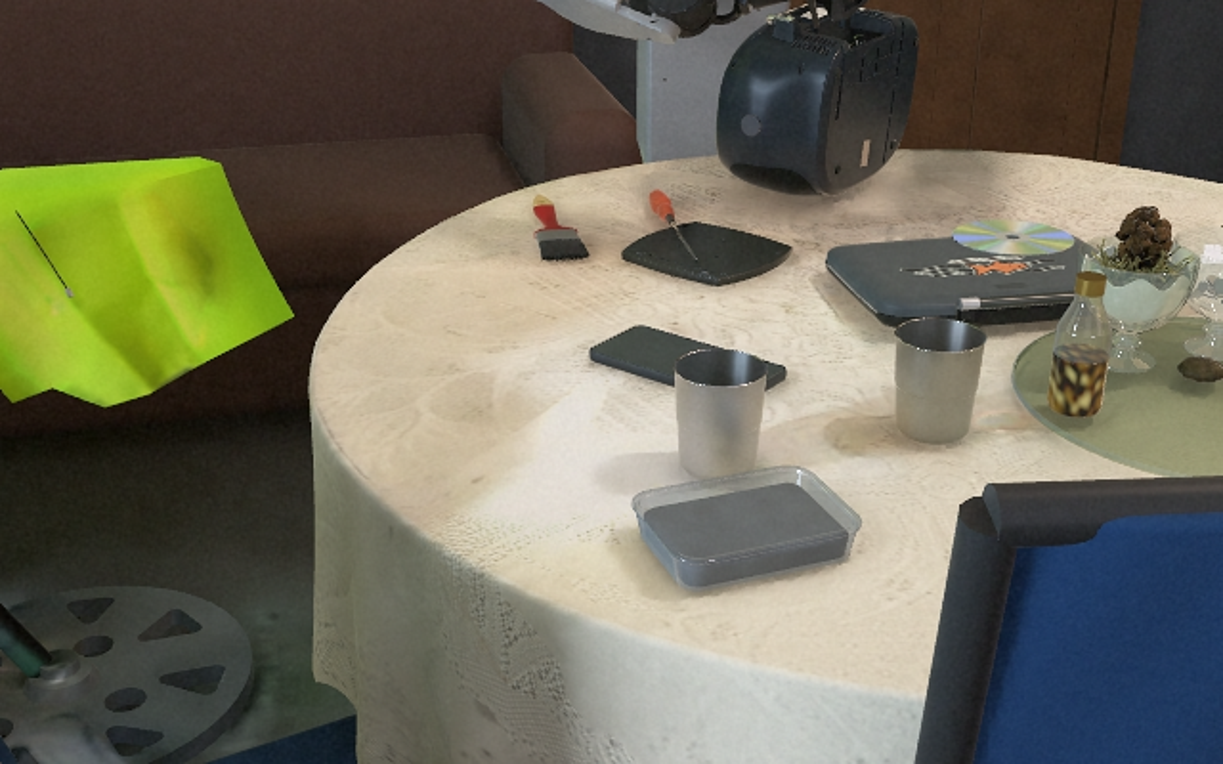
- the dark flat panel located at (711, 268) depth from viewpoint: 1.5 m
- camera-to-red handled paint brush distance: 1.6 m
- the silver metal cup located at (927, 400) span: 0.1 m
- the red handled paint brush located at (553, 249) → the small glass bottle located at (1082, 348) length: 0.6 m
- less depth (the small glass bottle vs the plastic box): the plastic box
- the small glass bottle size along longest axis: 0.1 m
